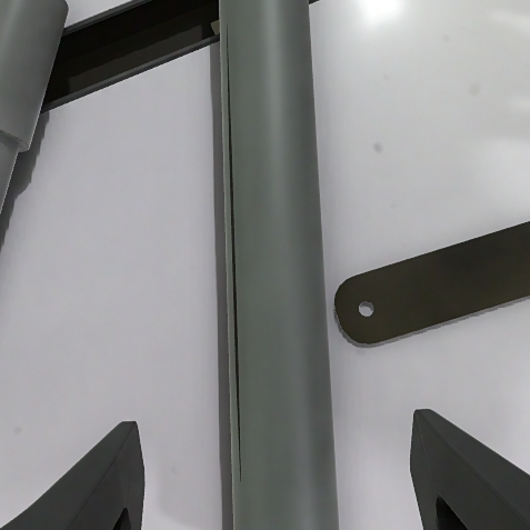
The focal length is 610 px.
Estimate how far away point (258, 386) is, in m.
0.15
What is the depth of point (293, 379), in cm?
15.2
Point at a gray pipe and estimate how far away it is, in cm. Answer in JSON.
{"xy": [281, 420], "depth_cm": 15.0}
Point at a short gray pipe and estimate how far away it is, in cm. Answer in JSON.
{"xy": [3, 89], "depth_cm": 17.5}
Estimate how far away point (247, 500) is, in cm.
15.1
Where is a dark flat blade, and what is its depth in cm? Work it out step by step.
Pixel: (403, 299)
Edge pixels: (491, 232), (512, 300)
Size in the image = sqrt((512 - 491)^2 + (300 - 232)^2) = 71 px
Physical size ≈ 2.1 cm
Depth = focal length * physical size / size in the image = 610 * 2.1 / 71 = 18.0 cm
